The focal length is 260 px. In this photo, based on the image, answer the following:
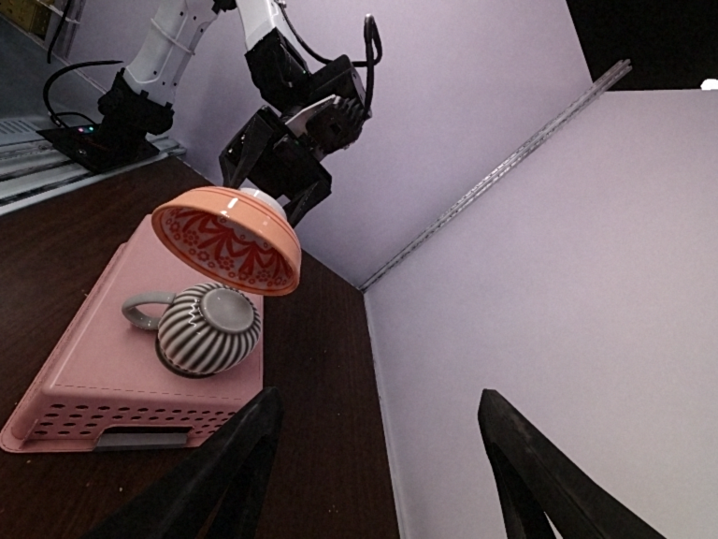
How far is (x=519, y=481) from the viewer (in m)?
0.075

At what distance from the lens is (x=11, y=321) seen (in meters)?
0.268

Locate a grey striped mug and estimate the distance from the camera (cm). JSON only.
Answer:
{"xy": [221, 324], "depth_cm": 26.0}

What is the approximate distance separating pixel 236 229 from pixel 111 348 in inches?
6.53

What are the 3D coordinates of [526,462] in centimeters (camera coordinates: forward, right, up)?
(6.3, 4.2, -4.8)

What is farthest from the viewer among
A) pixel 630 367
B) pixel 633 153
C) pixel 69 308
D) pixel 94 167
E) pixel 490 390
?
pixel 633 153

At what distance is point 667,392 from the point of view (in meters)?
0.342

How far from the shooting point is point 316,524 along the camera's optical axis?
353 millimetres

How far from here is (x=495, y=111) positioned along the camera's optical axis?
75.0 cm

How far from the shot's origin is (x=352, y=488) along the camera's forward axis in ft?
1.400

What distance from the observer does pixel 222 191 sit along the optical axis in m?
0.175

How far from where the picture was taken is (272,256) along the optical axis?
0.254 m

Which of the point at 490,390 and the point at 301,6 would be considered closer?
the point at 490,390

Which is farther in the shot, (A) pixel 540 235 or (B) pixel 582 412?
(A) pixel 540 235

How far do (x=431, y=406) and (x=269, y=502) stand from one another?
14.39 inches

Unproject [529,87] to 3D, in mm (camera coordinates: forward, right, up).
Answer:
(724, 484, 516)

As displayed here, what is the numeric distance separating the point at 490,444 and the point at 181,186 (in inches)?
29.32

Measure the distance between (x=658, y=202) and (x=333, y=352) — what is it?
0.713 m
